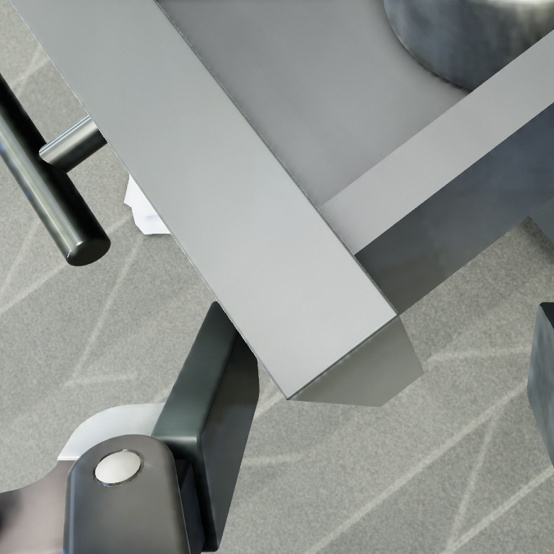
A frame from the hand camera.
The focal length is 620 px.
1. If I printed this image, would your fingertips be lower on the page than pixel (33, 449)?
no
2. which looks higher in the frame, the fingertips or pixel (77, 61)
pixel (77, 61)
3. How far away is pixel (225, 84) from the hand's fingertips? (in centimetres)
approximately 14.5 centimetres
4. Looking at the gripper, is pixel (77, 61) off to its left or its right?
left
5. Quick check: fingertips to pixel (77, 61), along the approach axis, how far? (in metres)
approximately 0.010 metres
